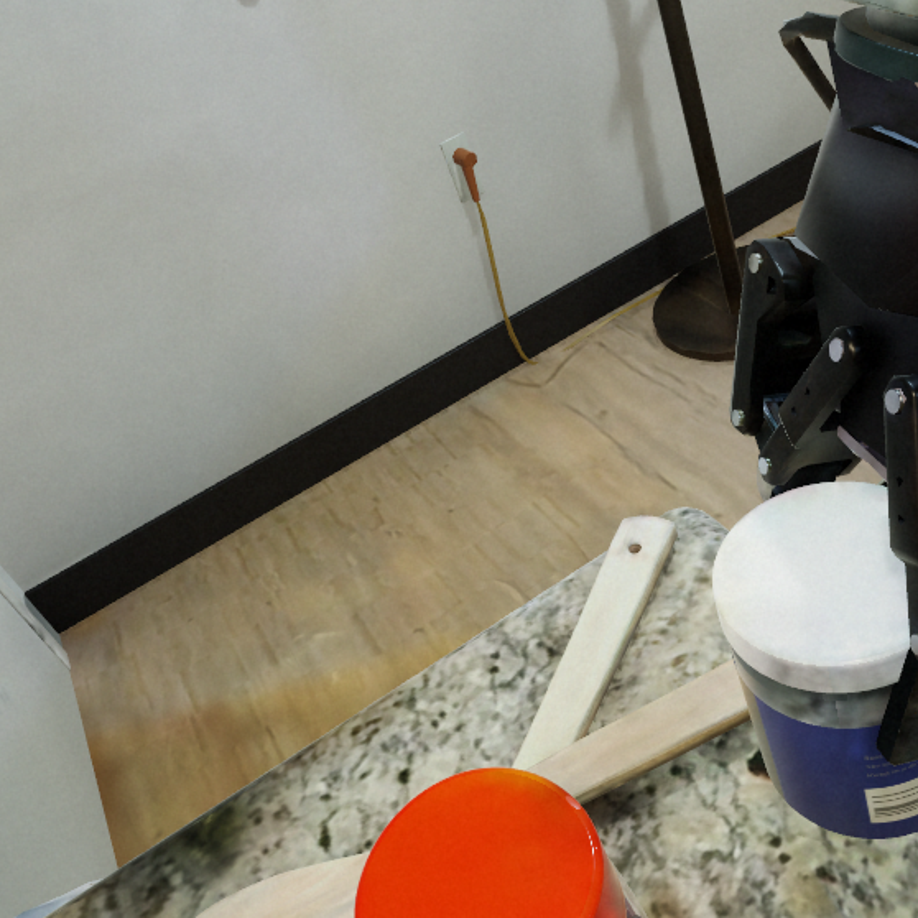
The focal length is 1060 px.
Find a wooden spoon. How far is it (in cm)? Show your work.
Position in the image: (556, 719)
Endpoints: (572, 636), (622, 658)
Apparent span = √((622 - 572)² + (658 - 636)²) = 55 px
Actual span ≈ 2.4 cm
Depth = focal length × actual span / apparent span = 1060 × 2.4 / 55 = 46.3 cm
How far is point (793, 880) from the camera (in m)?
0.357
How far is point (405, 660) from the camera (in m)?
1.675
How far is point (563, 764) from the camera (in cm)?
39.9
